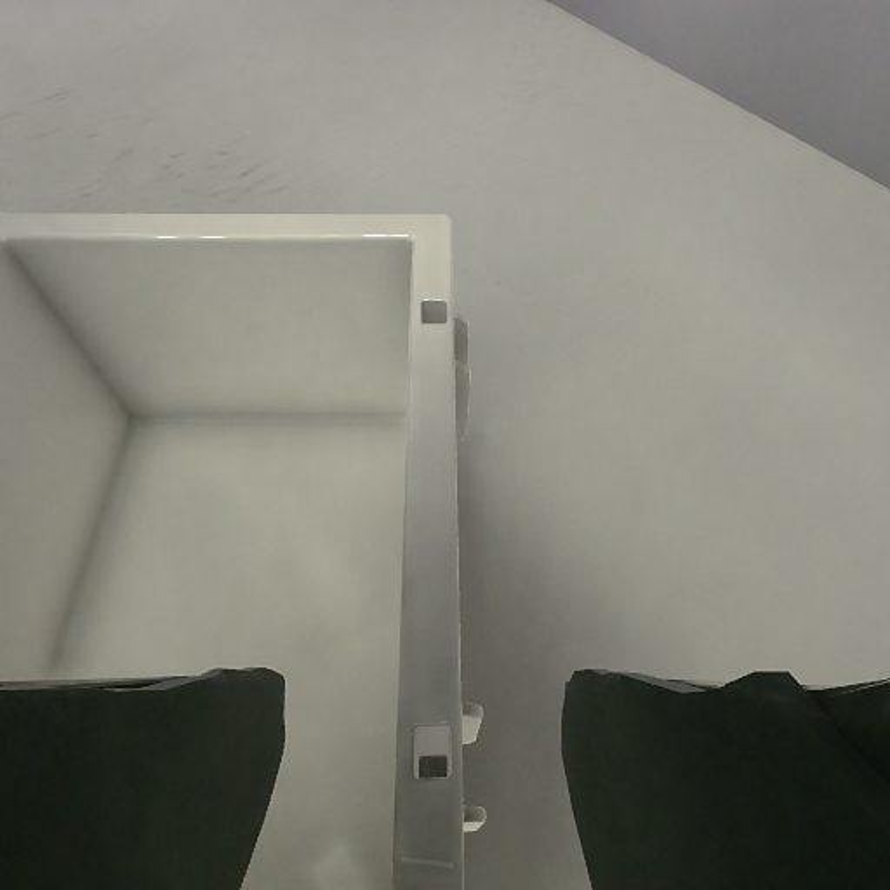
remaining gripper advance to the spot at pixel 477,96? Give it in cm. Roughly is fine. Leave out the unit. 30
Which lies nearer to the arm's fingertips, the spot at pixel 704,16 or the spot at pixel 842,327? spot at pixel 842,327
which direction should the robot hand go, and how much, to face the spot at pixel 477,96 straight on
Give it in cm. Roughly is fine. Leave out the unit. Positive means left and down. [-2, -11]
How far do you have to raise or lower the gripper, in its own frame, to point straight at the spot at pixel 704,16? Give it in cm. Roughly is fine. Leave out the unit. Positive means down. -15
